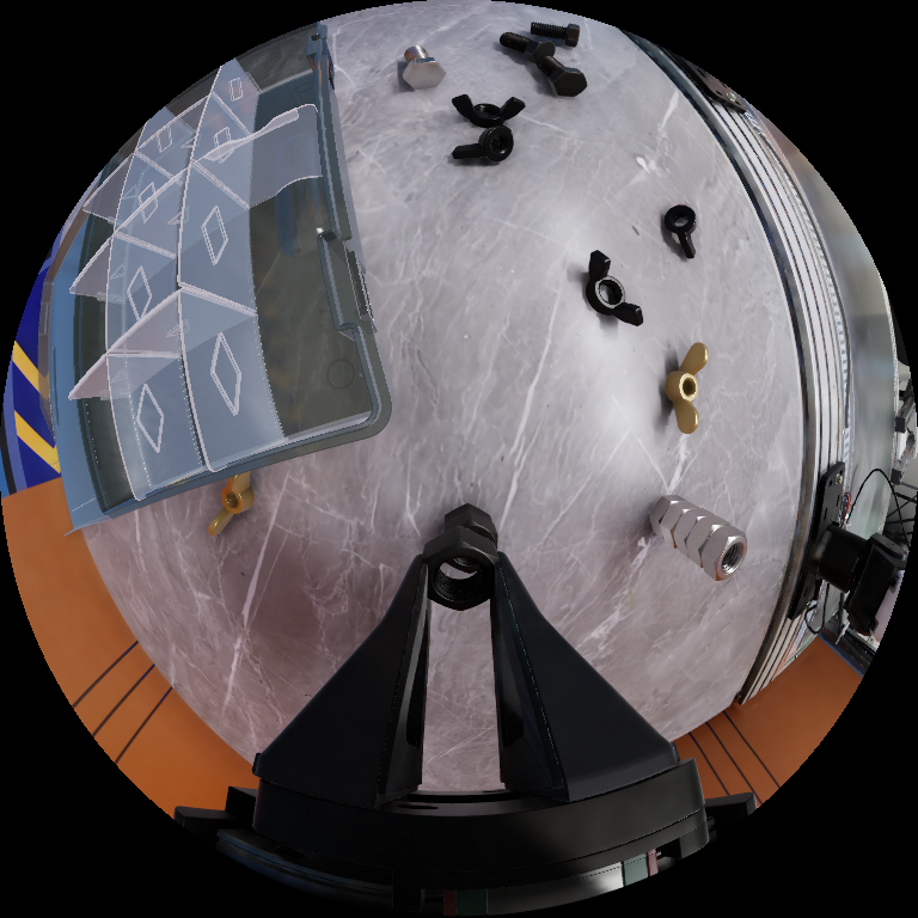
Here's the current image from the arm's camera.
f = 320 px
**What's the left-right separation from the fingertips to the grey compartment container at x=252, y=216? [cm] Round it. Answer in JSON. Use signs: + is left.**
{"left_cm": 12}

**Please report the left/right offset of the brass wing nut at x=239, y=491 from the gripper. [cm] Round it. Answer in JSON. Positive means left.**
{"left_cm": 11}

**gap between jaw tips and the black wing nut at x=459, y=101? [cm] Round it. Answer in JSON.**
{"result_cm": 23}

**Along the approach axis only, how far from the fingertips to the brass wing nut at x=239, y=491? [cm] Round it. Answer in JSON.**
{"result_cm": 4}

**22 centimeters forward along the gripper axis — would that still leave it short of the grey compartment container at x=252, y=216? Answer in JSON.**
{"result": false}

